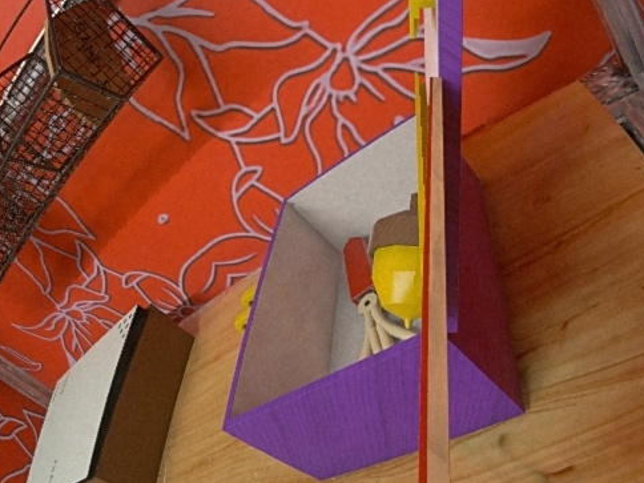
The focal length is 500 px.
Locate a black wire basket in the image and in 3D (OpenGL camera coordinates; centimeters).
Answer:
[80,79], at (-19.4, 12.7, -35.2)

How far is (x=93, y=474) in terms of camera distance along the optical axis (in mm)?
453

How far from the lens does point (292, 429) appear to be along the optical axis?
0.283 m

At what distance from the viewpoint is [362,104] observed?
523 millimetres

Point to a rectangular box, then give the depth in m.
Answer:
[169, 355], 0.619 m

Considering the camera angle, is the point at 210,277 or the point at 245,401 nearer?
the point at 245,401

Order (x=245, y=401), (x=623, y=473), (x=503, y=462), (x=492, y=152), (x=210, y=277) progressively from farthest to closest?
(x=210, y=277), (x=492, y=152), (x=245, y=401), (x=503, y=462), (x=623, y=473)

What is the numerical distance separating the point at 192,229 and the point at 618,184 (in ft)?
1.698

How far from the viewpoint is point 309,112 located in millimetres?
537

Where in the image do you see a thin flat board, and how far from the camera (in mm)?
[433,471], 49 mm

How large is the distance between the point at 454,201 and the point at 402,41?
36.1 centimetres

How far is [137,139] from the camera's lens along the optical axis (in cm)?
57.8

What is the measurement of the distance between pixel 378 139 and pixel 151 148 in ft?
1.015

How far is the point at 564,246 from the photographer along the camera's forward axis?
0.311 meters

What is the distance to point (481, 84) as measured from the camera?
1.602ft

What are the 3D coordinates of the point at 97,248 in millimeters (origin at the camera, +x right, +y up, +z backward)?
(-337, -2, -699)

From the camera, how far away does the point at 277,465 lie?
0.377m

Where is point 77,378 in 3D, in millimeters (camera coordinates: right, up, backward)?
(-370, -185, -665)

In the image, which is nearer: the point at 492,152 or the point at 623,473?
the point at 623,473

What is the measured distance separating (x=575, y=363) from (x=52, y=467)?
0.636m
